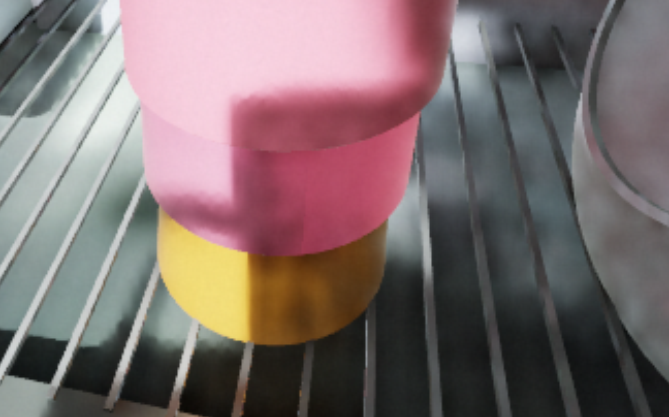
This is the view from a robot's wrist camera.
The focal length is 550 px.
[INFO] point [667, 242]/point [50, 308] farther from lens: point [50, 308]
[INFO] depth order point [240, 38] vs point [221, 147] - farther: point [221, 147]
[INFO] point [628, 13] depth from viewpoint: 19.4 cm
[INFO] front-most of point [343, 261], point [246, 100]: point [246, 100]
[INFO] point [343, 261] to point [246, 100] dist: 6.5 cm
[INFO] point [221, 147] distance from point [50, 308]: 12.6 cm
